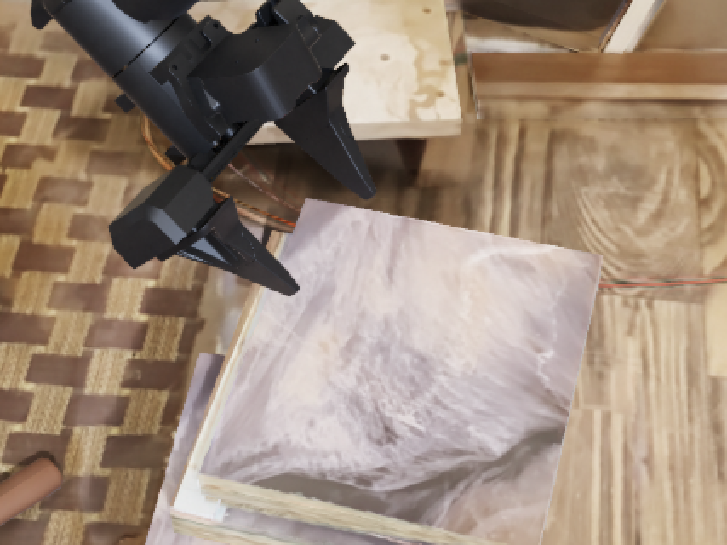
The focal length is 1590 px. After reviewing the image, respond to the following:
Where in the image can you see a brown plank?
(656, 91)

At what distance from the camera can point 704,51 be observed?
4.670 ft

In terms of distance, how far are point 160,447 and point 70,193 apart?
273mm

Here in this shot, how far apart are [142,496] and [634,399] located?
375 mm

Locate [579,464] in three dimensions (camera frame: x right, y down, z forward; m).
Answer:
(0.158, 0.140, 1.169)

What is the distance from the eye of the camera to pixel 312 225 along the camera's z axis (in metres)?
0.980

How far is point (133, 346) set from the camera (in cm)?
123.6

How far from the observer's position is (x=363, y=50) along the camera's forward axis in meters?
1.338

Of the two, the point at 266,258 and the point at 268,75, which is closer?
the point at 268,75

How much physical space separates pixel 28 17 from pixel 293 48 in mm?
706

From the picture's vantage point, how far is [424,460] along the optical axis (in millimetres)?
867

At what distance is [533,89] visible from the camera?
1.392 metres

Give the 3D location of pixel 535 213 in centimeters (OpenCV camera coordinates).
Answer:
(14.3, -4.9, 132.9)

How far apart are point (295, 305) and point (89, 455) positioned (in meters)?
0.305

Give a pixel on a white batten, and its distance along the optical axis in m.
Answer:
(634, 21), 1.448 m

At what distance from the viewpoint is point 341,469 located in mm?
864

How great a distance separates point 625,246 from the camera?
1306 mm

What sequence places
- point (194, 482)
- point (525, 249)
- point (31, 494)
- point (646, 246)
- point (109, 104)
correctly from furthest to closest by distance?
point (109, 104) > point (646, 246) > point (31, 494) > point (525, 249) > point (194, 482)
